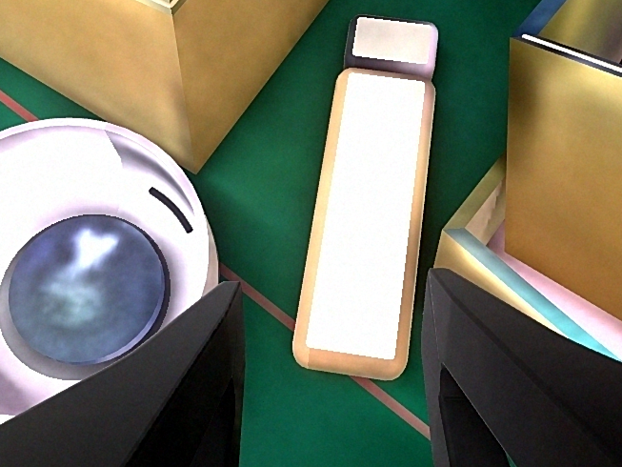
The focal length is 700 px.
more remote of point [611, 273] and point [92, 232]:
Point [92, 232]
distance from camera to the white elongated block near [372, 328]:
15.0 centimetres
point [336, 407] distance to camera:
15.5 centimetres
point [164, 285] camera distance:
16.3 centimetres
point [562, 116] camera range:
11.2 centimetres
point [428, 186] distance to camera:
17.5 centimetres
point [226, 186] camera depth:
17.5 centimetres
